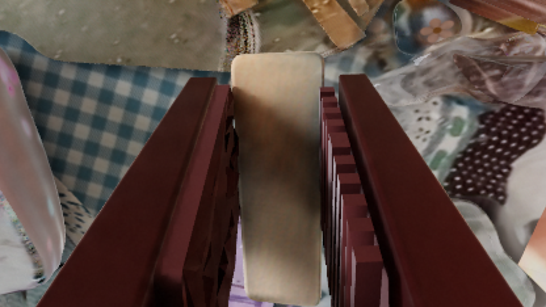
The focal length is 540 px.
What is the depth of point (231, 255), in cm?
6.9
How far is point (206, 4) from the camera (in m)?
0.289
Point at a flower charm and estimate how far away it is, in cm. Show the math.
Location: (410, 24)
Edges: (394, 34), (451, 7)
Size in the image = sqrt((451 - 394)**2 + (34 - 7)**2) = 63 px
True size ~ 3.4 cm
Distance from the camera = focal length * true size / size in the image = 540 * 3.4 / 63 = 29.1 cm
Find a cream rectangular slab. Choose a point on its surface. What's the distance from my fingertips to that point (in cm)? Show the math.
Where the fingertips would meet: pixel (280, 148), depth ~ 8.1 cm
Cream rectangular slab: pixel (271, 183), depth ~ 8.0 cm
Forward = object depth - fingertip depth = 8.0 - 8.1 = -0.1 cm
Right of the fingertips ~ -0.1 cm
Down from the fingertips ~ 0.5 cm
Straight-line distance = sqrt(forward**2 + right**2 + down**2) = sqrt((-0.1)**2 + (-0.1)**2 + 0.5**2) = 0.5 cm
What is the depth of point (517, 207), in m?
0.324
